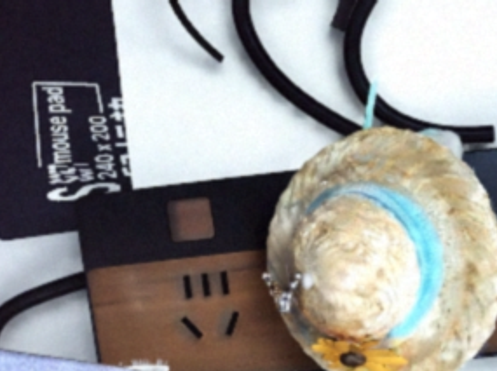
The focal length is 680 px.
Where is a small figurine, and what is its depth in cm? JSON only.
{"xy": [377, 279], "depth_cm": 16.6}
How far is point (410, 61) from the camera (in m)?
0.268
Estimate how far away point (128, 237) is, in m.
0.235
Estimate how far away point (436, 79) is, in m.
0.267
